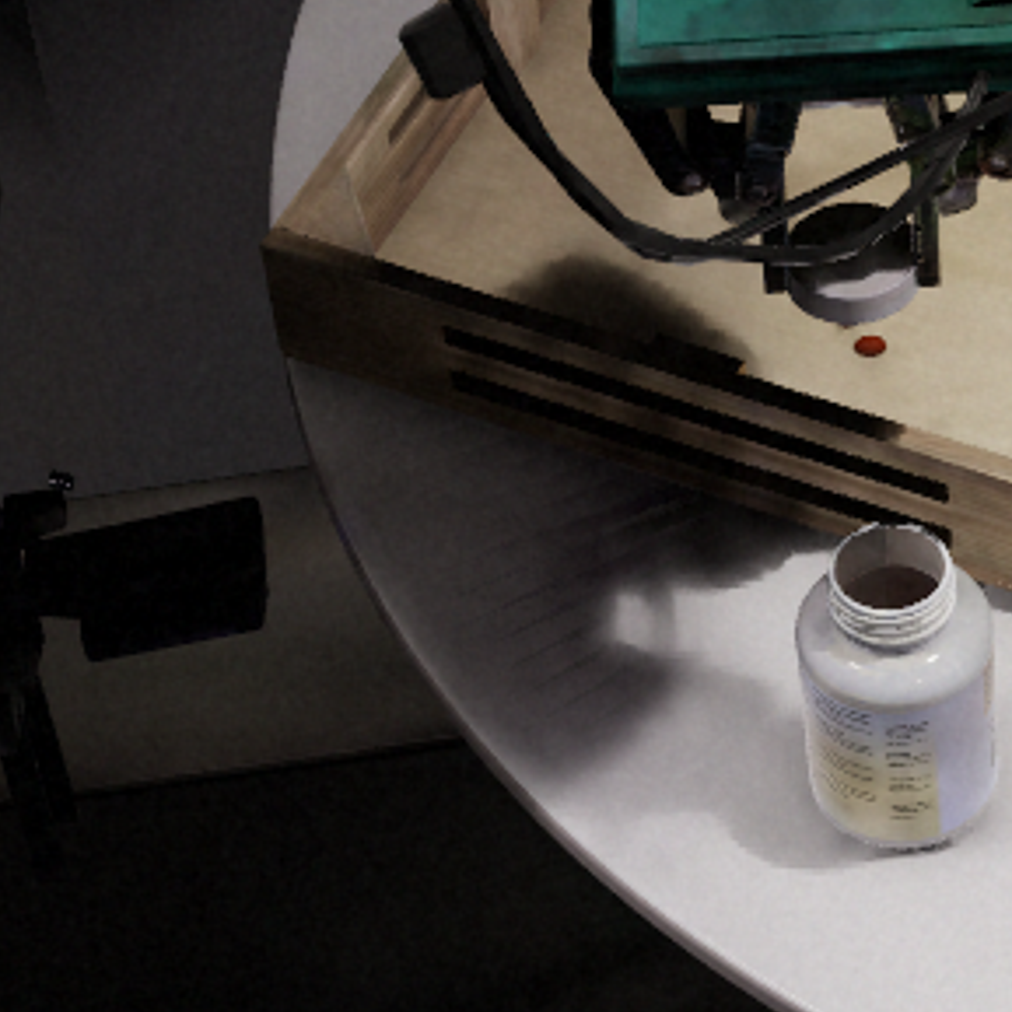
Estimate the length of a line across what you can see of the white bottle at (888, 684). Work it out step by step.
Physical size ≈ 5.4 cm
Edge pixels: (802, 688), (994, 680)
Size in pixels = sqrt((994 - 802)^2 + (688 - 680)^2) = 192 px
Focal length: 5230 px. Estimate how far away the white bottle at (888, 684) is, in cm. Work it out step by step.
Depth = focal length * physical size / size in pixels = 5230 * 5.4 / 192 = 147.1 cm
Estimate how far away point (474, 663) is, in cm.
157.7
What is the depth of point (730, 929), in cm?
150.4
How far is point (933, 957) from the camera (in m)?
1.491
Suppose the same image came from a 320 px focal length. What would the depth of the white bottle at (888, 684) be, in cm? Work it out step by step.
Depth = focal length * physical size / size in pixels = 320 * 5.4 / 192 = 9.0 cm
